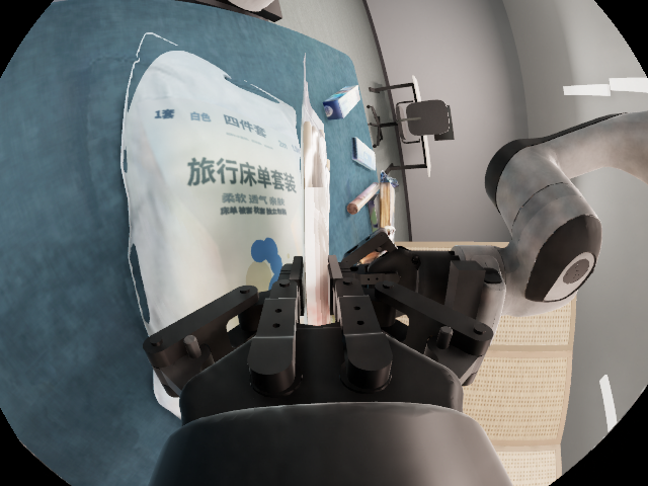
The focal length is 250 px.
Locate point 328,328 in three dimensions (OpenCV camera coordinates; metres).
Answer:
(0.002, 0.030, 0.086)

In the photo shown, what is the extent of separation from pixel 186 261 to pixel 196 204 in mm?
43

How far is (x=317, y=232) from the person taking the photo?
12.8 centimetres

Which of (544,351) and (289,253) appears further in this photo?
(544,351)

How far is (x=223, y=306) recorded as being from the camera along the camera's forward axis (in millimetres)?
97

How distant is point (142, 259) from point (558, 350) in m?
1.543

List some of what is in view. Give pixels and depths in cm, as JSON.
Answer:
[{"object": "long cylinder", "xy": [351, 206], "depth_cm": 49.5}]

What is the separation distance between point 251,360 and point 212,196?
0.481 feet

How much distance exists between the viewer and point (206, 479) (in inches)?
0.70

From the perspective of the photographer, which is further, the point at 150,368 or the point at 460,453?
the point at 150,368

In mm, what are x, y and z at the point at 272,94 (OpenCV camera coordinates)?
(-68, -197, 288)

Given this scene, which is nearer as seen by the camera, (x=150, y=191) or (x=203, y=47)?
(x=150, y=191)

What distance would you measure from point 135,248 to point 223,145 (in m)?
0.107

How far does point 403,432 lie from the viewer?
2.4 centimetres

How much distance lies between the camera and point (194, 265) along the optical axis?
0.168 metres

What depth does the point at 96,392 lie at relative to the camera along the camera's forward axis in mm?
104

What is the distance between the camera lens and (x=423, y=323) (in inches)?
3.54

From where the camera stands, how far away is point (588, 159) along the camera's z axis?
166 millimetres
